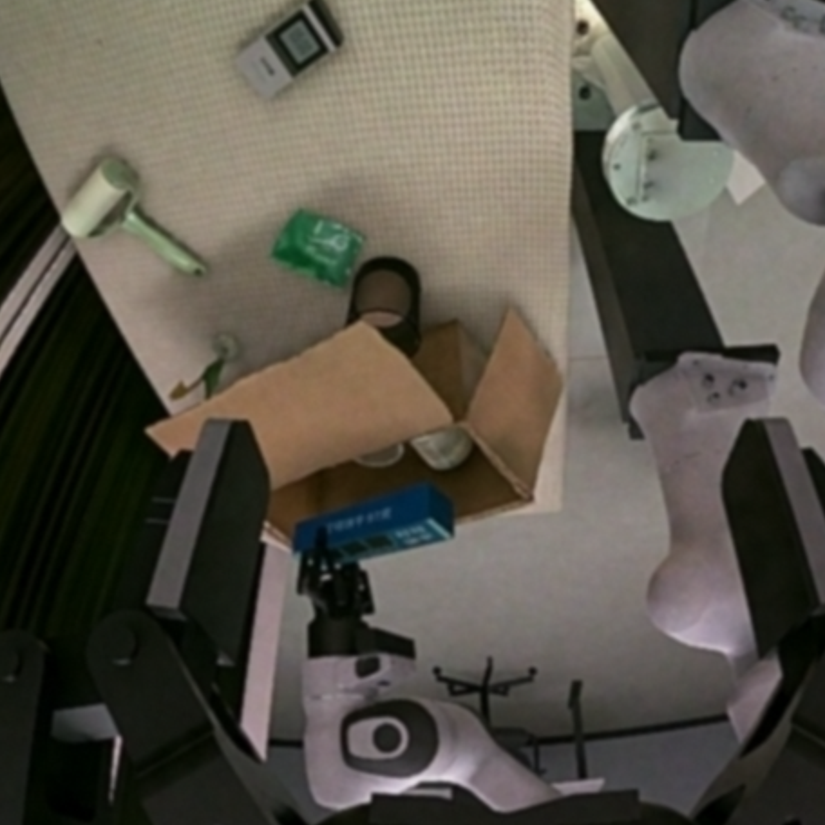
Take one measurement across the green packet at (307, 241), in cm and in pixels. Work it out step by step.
Physical span ≈ 9.2 cm
Opposite edges: (282, 230), (352, 263)
Apparent span = √((352 - 282)² + (263 - 230)²) = 77 px
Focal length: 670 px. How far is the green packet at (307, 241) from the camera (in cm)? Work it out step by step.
Depth = focal length × physical span / apparent span = 670 × 9.2 / 77 = 80.1 cm
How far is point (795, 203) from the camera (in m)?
0.46
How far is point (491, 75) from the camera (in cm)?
63.5
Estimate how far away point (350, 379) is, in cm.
67.8
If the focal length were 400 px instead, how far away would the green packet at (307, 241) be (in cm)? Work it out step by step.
Depth = focal length × physical span / apparent span = 400 × 9.2 / 77 = 47.8 cm
